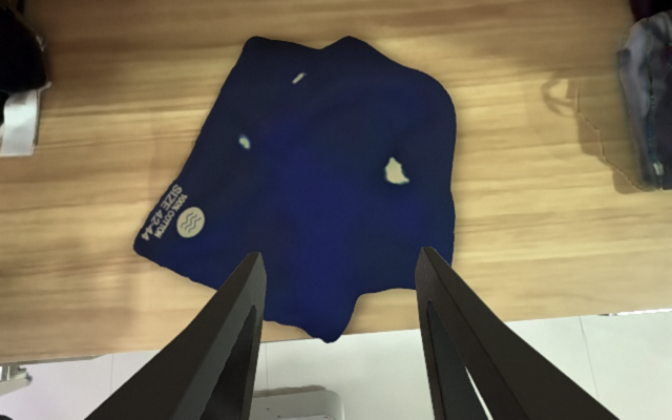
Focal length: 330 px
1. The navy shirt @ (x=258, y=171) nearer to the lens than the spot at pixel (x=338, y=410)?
Yes
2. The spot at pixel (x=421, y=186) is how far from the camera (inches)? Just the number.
12.2
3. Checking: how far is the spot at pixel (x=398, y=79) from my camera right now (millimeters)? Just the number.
336
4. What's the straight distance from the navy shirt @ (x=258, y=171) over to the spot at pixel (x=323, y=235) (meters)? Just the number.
0.090
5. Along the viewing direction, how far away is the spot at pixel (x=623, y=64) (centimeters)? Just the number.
33.7
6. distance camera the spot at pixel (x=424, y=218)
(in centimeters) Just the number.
30.5
